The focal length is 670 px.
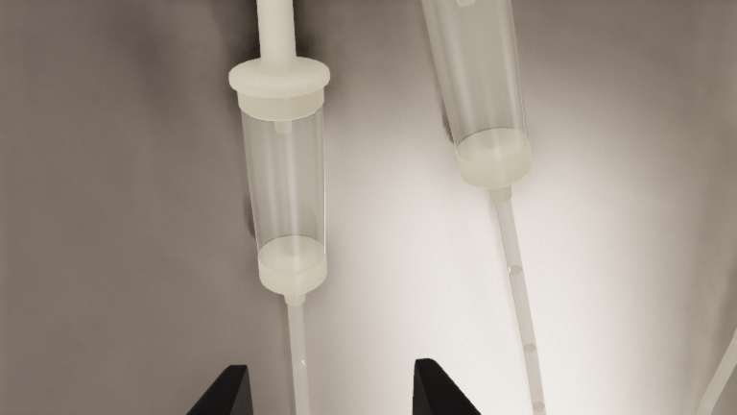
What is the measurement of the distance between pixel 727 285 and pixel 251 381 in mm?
116

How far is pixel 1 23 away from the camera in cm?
12.0

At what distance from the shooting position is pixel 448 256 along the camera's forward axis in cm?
15.0

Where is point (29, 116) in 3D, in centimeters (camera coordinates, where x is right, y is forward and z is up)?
(-6.5, 12.9, 1.7)

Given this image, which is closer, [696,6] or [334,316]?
[696,6]

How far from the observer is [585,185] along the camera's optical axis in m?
0.14

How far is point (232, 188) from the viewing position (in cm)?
13.9

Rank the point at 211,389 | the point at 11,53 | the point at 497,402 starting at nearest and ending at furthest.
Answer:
the point at 211,389
the point at 11,53
the point at 497,402

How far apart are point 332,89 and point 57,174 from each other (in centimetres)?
5.8

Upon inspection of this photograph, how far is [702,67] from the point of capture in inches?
5.19

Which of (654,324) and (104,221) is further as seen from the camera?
(654,324)

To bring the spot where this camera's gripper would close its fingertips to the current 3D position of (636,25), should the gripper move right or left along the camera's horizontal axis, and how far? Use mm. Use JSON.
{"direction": "right", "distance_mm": 57}

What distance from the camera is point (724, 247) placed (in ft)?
0.50

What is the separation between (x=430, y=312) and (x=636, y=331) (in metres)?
0.05

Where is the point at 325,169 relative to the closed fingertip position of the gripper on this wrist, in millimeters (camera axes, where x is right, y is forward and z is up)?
(-3, 30, 37)

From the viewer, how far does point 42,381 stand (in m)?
0.16

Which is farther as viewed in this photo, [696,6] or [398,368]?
[398,368]

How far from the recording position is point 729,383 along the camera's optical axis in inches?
6.85

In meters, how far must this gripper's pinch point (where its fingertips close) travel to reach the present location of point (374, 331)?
0.05

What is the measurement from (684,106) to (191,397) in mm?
131

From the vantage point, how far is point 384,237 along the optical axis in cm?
14.7

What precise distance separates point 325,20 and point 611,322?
3.89 inches

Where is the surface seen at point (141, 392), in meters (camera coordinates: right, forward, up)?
(-0.056, 0.165, -0.045)

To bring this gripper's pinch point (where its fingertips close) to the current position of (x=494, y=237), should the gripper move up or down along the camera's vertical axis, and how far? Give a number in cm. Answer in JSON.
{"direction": "up", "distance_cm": 2.3}

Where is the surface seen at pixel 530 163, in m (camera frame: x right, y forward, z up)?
(0.031, 0.127, 0.008)

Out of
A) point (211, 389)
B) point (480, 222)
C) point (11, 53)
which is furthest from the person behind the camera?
point (480, 222)
